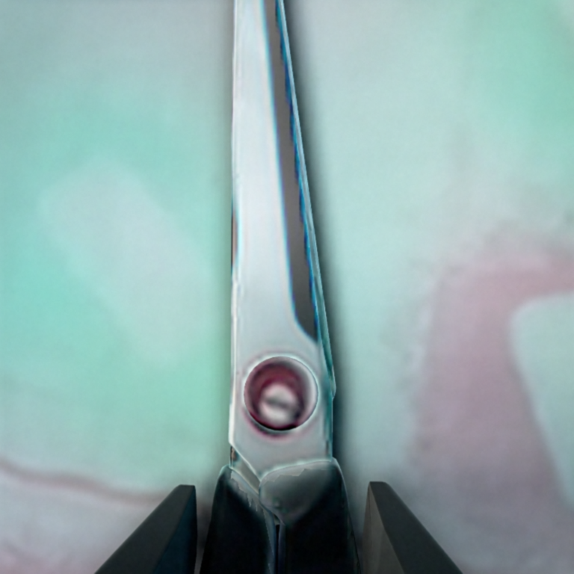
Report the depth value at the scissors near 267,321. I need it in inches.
Around 4.2 in.
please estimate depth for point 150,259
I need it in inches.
Estimated at 4.6 in.
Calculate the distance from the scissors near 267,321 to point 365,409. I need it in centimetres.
It's about 2.6 cm.
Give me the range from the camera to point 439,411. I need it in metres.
0.116 m, roughly.
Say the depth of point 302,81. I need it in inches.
Somewhere near 4.6 in.
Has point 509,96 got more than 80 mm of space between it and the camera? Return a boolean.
True
